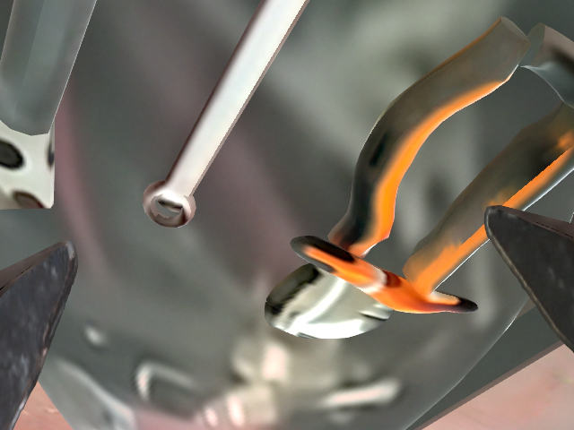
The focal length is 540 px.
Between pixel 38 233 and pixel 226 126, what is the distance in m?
0.13

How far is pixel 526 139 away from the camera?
200mm

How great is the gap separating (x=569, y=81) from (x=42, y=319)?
0.17 m

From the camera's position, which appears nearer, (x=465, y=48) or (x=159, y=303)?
(x=465, y=48)

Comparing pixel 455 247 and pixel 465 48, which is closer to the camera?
pixel 465 48

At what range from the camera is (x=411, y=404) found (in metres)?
0.33

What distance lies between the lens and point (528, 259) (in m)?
0.11

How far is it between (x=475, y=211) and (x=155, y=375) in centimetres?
23.7

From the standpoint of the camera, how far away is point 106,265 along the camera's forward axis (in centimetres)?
29.5

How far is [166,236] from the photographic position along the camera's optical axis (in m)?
0.28

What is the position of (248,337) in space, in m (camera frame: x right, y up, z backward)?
(-0.022, -0.071, -0.313)

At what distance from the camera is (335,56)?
0.676 feet

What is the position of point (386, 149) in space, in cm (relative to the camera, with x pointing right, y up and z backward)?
(3.8, 2.5, -20.7)

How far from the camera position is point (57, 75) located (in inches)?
8.05

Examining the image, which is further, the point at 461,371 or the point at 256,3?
the point at 461,371

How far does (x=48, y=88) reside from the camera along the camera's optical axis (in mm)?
206

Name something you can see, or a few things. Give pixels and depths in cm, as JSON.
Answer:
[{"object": "orange handled pliers", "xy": [298, 309], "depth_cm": 28.5}, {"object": "silver ring spanner", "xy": [191, 166], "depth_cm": 24.0}]

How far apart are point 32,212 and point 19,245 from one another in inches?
1.17
